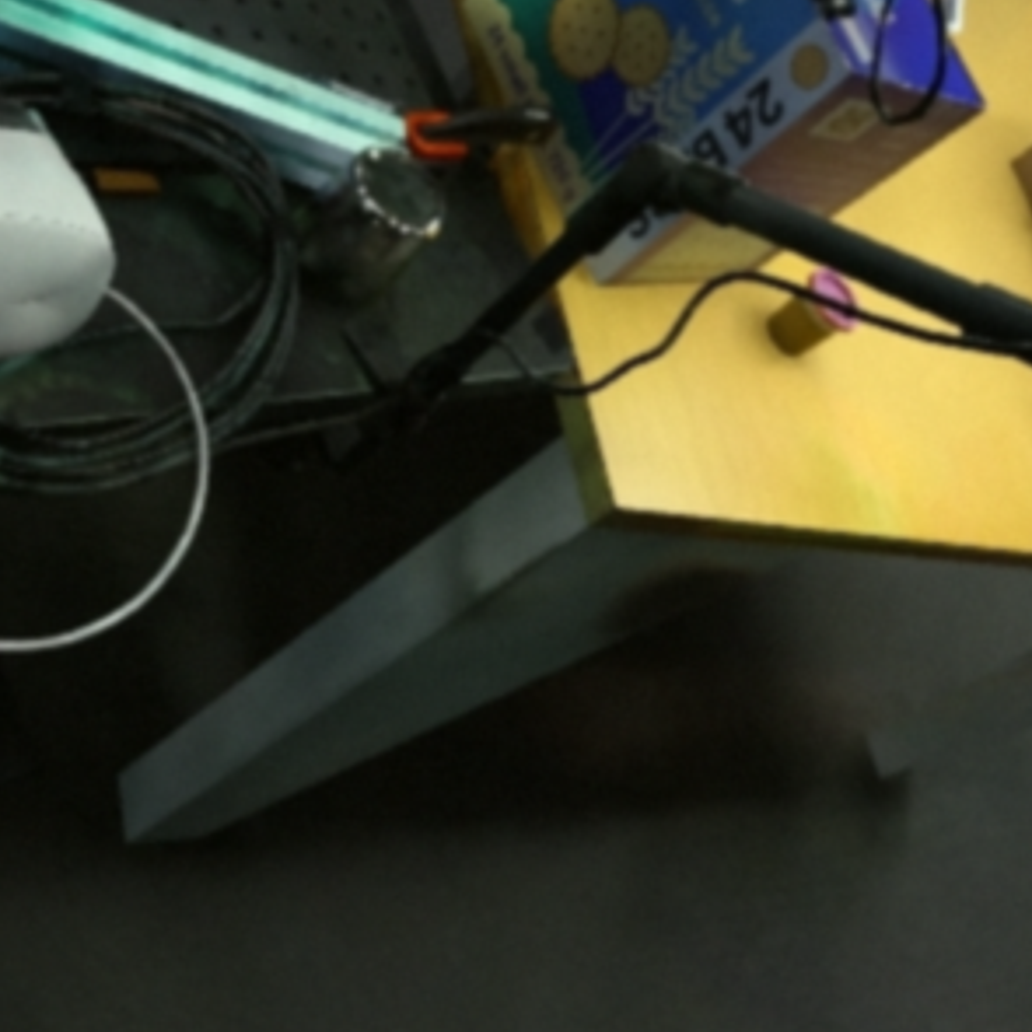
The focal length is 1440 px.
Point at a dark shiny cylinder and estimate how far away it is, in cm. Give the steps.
Position in the image: (355, 243)
Opposite edges: (306, 286), (424, 168)
Size in pixels = √((424 − 306)² + (286 − 168)²) = 167 px
Physical size ≈ 9.1 cm
Depth = focal length × physical size ÷ size in pixels = 1440 × 9.1 ÷ 167 = 78.5 cm
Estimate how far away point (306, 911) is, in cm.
144.7
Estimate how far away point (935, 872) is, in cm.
214.4
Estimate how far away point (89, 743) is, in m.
1.376
